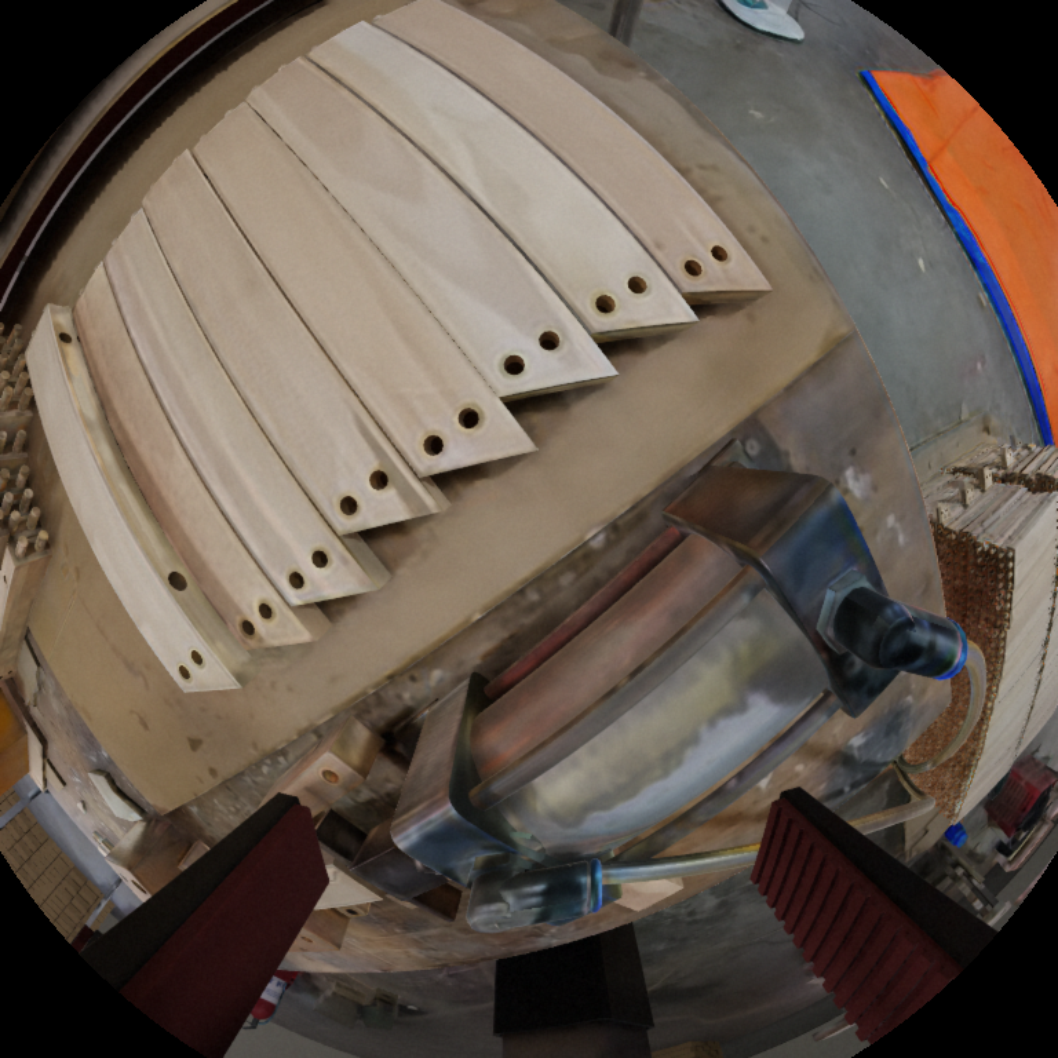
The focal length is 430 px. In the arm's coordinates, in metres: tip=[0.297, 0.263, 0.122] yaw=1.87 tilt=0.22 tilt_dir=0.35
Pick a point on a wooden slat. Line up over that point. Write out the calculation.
Wooden slat: at (354, 276)
Spot straight below the gripper: (530, 609)
Offset right in the picture ≈ -0.075 m
Offset up in the picture ≈ 0.153 m
Picture right, in the arm's axes = (cos(yaw), sin(yaw)) = (cos(1.87), sin(1.87)) = (-0.295, 0.956)
Picture up, in the arm's axes = (-sin(yaw), cos(yaw)) = (-0.956, -0.295)
Move = offset right × picture right + offset up × picture up = -0.075 × (-0.295, 0.956) + 0.153 × (-0.956, -0.295) = (-0.124, -0.117) m
Goal = tip + move = (0.297, 0.263) + (-0.124, -0.117) = (0.173, 0.146) m
Distance to move = √((-0.124)² + (-0.117)²) = 0.170 m
Lined up already (within 0.02 m)? 0.170 ≥ 0.02, so no
